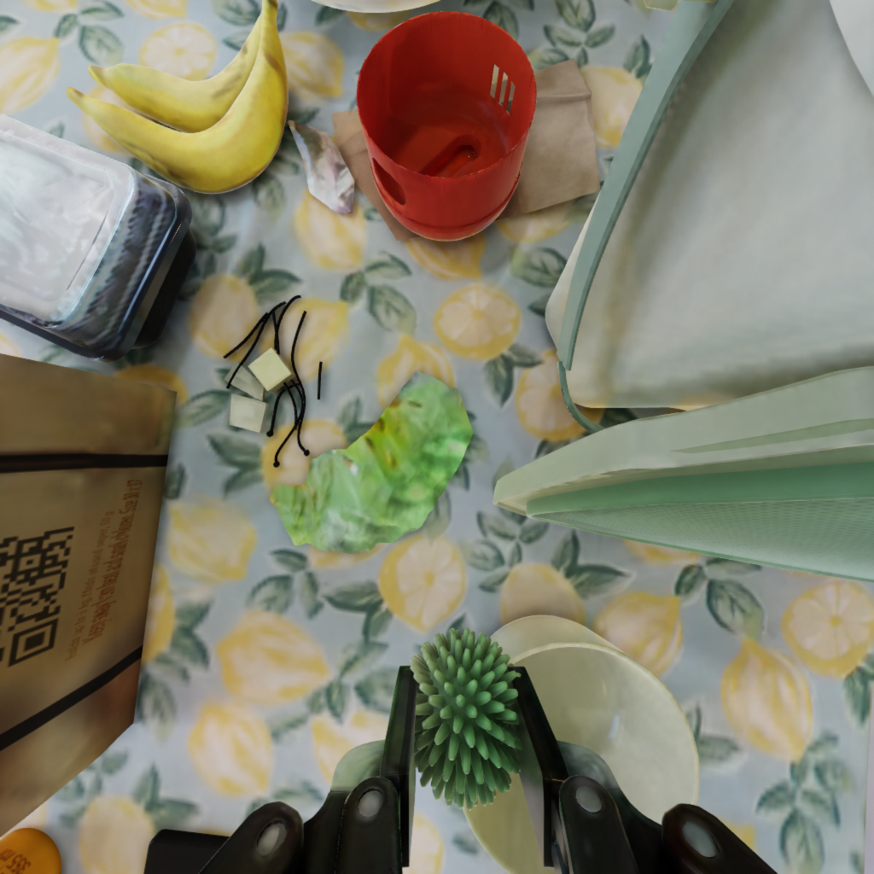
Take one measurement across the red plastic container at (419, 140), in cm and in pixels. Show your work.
Physical size ≈ 12.1 cm
Edge pixels: (366, 143), (535, 105)
Size in the image = √((535 − 366)² + (143 − 105)²) = 173 px
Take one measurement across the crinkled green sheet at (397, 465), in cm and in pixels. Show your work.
Physical size ≈ 18.1 cm
Edge pixels: (300, 545), (465, 410)
Size in the image = √((465 − 300)² + (545 − 410)²) = 213 px
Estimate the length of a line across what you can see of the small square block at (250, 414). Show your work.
Physical size ≈ 3.1 cm
Edge pixels: (230, 409), (265, 418)
Size in the image = √((265 − 230)² + (418 − 409)²) = 36 px
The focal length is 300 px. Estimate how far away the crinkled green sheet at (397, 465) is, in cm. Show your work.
Distance from the camera = focal length × physical size / size in the image = 300 × 18.1 / 213 = 25.5 cm
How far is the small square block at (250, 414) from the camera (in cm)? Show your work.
Distance from the camera = focal length × physical size / size in the image = 300 × 3.1 / 36 = 25.8 cm
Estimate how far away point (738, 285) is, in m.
0.093
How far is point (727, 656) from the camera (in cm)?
24.2
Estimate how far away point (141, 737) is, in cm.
25.2
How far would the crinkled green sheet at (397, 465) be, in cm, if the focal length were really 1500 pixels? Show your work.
Distance from the camera = focal length × physical size / size in the image = 1500 × 18.1 / 213 = 127.5 cm
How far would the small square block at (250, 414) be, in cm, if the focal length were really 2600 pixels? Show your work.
Distance from the camera = focal length × physical size / size in the image = 2600 × 3.1 / 36 = 223.9 cm
